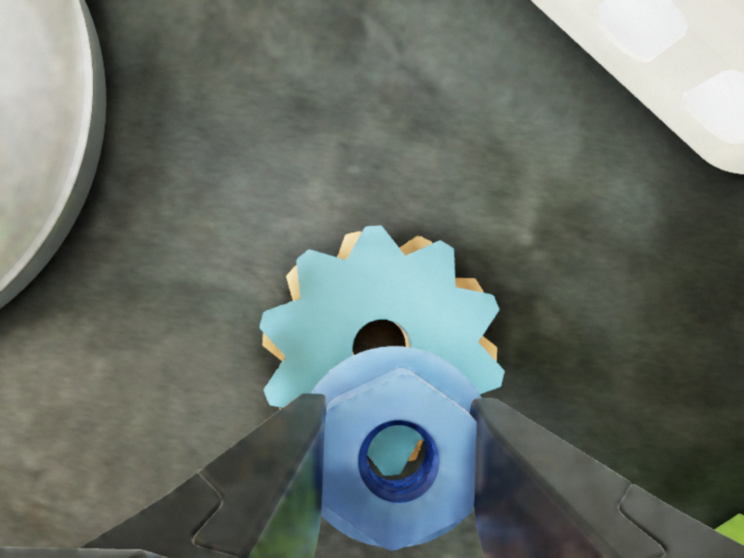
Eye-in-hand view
Operator: Is the light blue gear at (391, 280) left or right of the gripper, and by how much? I need it in mm. Just the number. Positive means left.
Robot: -2
Operator: How much further along its pointing direction must the tool tip go to reach the level of the light blue gear at (391, 280)? I need it in mm. Just the number.
Robot: 40
